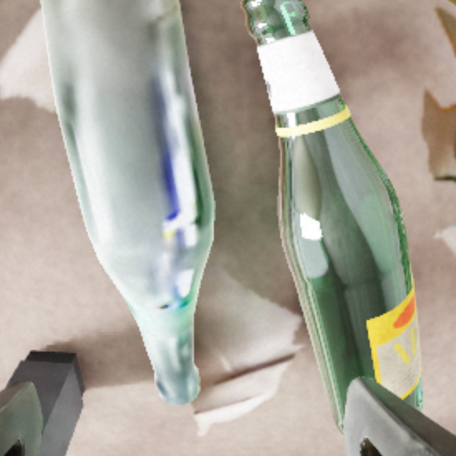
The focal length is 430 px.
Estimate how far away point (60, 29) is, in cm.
15.4
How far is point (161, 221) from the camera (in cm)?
19.1
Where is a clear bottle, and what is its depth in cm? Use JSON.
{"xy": [88, 48], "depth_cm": 15.4}
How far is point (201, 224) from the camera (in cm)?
20.4
